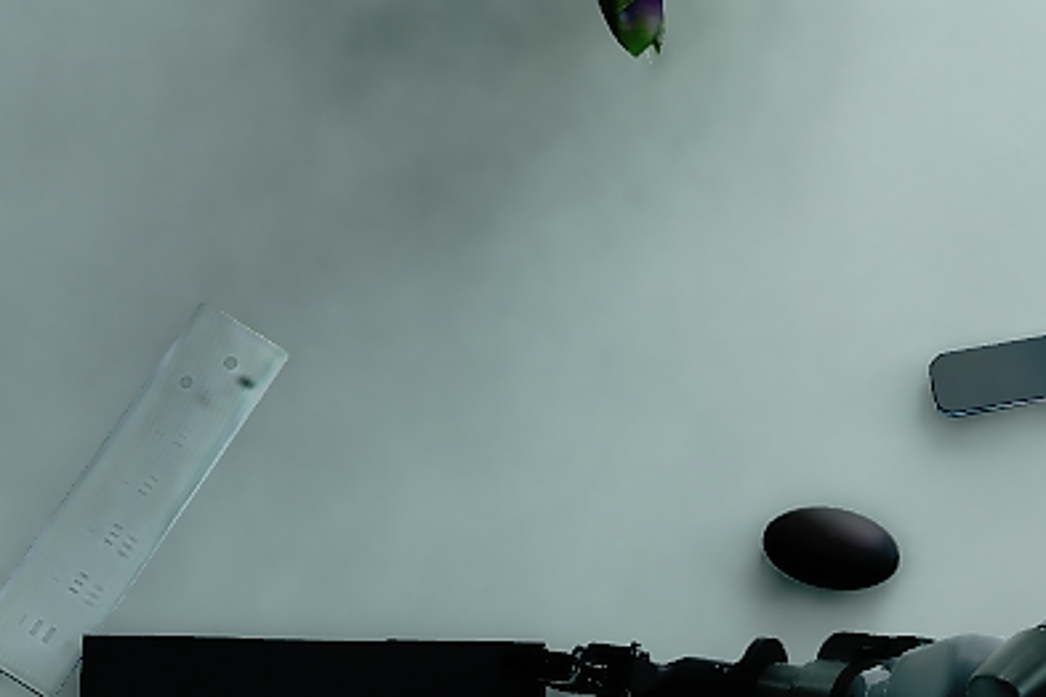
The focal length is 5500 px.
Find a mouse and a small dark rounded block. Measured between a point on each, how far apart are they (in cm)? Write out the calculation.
Mouse: at (855, 557), depth ≈ 383.5 cm
Small dark rounded block: at (986, 371), depth ≈ 388.7 cm
Offset in the image plane ≈ 16.0 cm
Depth offset = 388.7 - 383.5 = 5.2 cm
Distance = √(offset in the image plane² + depth offset²) = √(16.0² + 5.2²) = 16.8 cm
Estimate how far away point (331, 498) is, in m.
3.892
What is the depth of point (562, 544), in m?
3.877
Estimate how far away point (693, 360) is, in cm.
391.2
